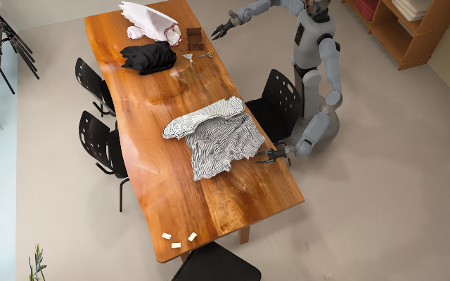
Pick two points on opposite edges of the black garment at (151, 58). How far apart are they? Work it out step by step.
True size ≈ 39.1 cm
Endpoints: (125, 63), (175, 54)
Size in the image = √((175 - 125)² + (63 - 54)²) = 51 px
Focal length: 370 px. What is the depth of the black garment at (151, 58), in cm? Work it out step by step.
Distance = focal length · true size / size in the image = 370 · 39.1 / 51 = 283.7 cm
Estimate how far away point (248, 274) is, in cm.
228.8
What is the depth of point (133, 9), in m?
2.999
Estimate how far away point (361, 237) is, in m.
2.857
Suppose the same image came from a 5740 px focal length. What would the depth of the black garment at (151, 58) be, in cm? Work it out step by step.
Distance = focal length · true size / size in the image = 5740 · 39.1 / 51 = 4400.7 cm
